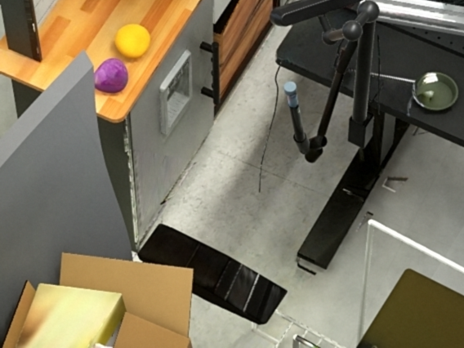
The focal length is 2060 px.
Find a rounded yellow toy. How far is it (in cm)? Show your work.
Location: (131, 40)
Edge pixels: (120, 28), (145, 52)
Size in the image = √((145 − 120)² + (52 − 28)²) = 35 px
True size ≈ 6.6 cm
Distance from the camera = focal length × true size / size in the image = 2060 × 6.6 / 35 = 388.5 cm
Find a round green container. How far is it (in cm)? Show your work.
Location: (428, 90)
Edge pixels: (412, 91), (458, 91)
Size in the image = 458 − 412 = 46 px
True size ≈ 8.2 cm
Distance from the camera = focal length × true size / size in the image = 2060 × 8.2 / 46 = 367.2 cm
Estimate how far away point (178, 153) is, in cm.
430.7
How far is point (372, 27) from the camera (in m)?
3.441
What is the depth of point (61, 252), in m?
3.364
